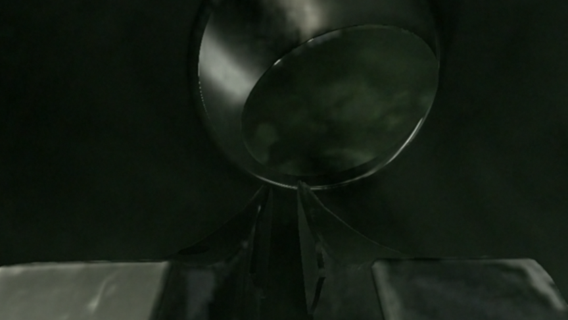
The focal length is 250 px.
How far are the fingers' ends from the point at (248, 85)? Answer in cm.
10.9
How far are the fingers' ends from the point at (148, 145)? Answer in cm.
8.1
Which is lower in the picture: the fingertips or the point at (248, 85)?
the fingertips
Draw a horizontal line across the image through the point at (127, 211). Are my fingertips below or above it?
above
